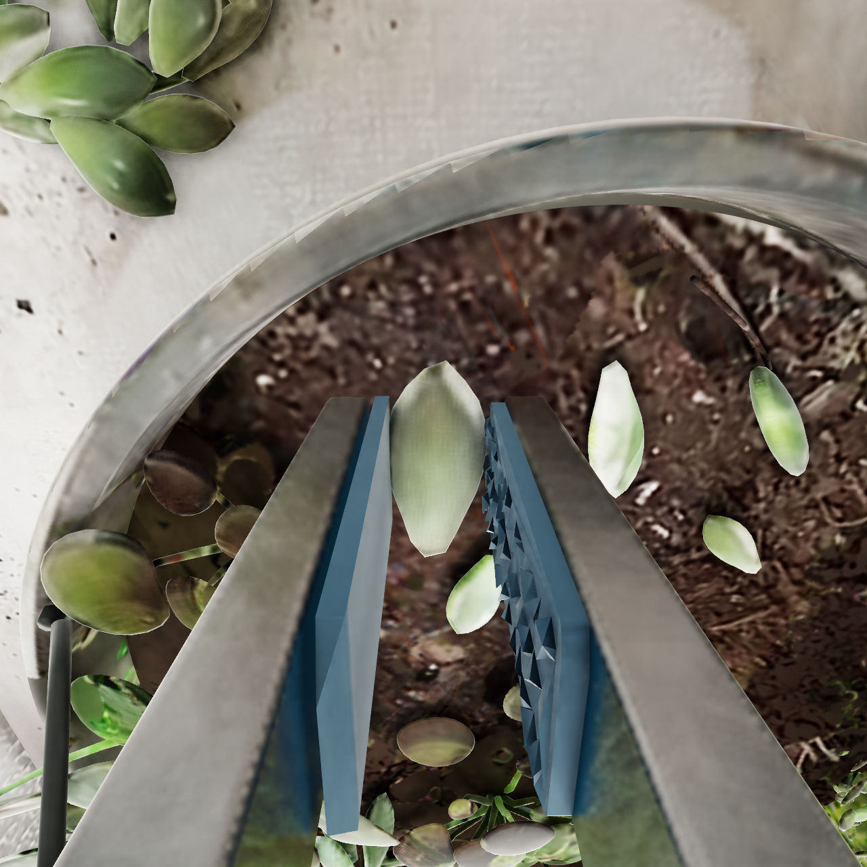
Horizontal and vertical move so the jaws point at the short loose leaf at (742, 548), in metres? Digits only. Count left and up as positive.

(-0.073, -0.041)

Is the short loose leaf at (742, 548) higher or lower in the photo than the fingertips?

lower

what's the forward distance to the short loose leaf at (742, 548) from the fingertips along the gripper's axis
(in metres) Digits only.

0.044

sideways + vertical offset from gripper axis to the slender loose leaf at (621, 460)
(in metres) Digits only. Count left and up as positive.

(-0.040, -0.016)

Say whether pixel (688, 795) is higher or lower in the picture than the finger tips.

lower

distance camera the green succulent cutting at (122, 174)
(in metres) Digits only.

0.169

